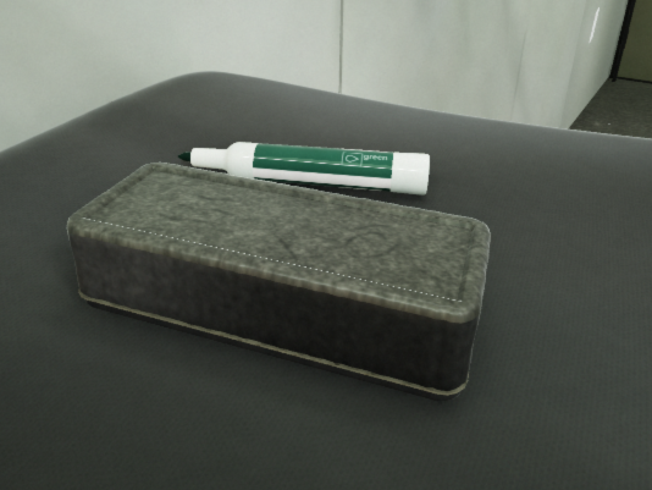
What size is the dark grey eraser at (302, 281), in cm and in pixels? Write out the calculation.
True size: about 12.1 cm
Edges: (68, 238), (479, 314)
Apparent size = sqrt((479 - 68)^2 + (314 - 238)^2) = 418 px
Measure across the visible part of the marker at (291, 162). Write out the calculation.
True size: about 11.5 cm
Edges: (182, 153), (428, 174)
Apparent size = sqrt((428 - 182)^2 + (174 - 153)^2) = 247 px
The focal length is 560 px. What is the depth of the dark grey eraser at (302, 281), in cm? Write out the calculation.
Distance from the camera = focal length * true size / apparent size = 560 * 12.1 / 418 = 16.2 cm
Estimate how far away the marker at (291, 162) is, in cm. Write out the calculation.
Distance from the camera = focal length * true size / apparent size = 560 * 11.5 / 247 = 26.1 cm
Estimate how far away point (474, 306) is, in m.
0.140
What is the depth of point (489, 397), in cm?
15.5
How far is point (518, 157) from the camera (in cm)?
30.2
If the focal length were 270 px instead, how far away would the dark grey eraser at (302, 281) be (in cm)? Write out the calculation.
Distance from the camera = focal length * true size / apparent size = 270 * 12.1 / 418 = 7.8 cm
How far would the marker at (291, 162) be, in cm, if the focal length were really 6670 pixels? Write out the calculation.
Distance from the camera = focal length * true size / apparent size = 6670 * 11.5 / 247 = 310.5 cm
